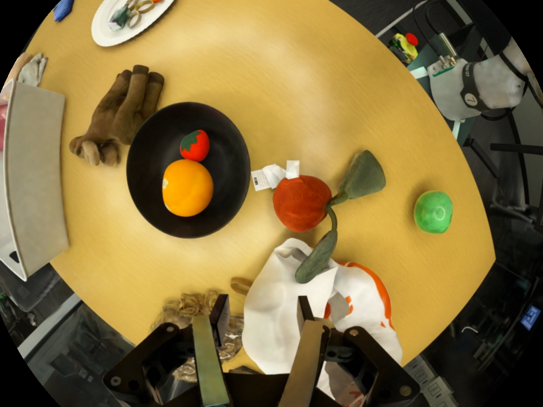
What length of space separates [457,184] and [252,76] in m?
0.475

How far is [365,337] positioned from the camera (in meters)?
0.084

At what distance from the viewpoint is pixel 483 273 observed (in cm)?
39.5

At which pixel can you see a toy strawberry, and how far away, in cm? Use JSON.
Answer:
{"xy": [199, 149], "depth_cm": 23.6}

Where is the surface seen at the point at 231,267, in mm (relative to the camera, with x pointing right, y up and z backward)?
(-67, -109, -325)

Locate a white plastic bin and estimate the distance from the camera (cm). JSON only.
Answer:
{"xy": [45, 213], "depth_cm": 22.4}

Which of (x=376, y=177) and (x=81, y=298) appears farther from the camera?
(x=81, y=298)

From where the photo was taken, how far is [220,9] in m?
0.227

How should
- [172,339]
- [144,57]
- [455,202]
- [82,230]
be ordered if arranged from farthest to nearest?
[455,202], [82,230], [144,57], [172,339]

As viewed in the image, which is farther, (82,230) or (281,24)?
(82,230)

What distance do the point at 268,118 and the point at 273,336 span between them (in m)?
0.301

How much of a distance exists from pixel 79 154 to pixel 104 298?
0.343 m

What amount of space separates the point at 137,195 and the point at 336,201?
10.70 inches

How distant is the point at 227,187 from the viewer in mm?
288

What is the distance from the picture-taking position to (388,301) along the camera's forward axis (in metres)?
0.247

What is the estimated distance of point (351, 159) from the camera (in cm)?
29.6

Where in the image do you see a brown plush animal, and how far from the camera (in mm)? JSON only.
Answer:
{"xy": [115, 126], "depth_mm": 215}

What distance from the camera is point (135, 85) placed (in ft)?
0.680

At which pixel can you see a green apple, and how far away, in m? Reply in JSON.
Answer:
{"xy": [435, 221], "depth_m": 0.251}

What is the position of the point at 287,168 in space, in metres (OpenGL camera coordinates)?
(0.020, 0.044, -0.251)

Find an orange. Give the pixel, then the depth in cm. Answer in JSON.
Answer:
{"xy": [182, 193], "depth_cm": 21.7}

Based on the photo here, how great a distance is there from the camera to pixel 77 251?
30.7 cm
